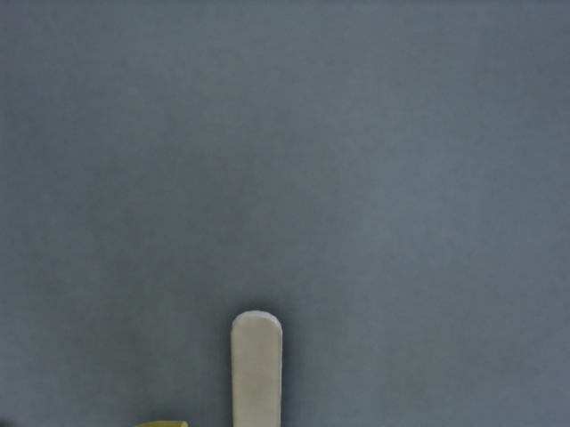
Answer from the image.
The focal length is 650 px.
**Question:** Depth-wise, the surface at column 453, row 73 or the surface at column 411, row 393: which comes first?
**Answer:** the surface at column 453, row 73

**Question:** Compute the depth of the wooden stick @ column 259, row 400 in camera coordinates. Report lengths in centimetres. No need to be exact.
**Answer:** 9cm

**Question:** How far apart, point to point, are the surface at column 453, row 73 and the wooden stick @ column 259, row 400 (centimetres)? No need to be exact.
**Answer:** 5cm

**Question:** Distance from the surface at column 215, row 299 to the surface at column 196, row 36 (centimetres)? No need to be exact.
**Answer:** 4cm

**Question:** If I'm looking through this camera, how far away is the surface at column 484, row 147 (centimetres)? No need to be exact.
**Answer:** 8cm

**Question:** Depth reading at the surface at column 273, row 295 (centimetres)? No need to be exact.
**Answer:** 9cm

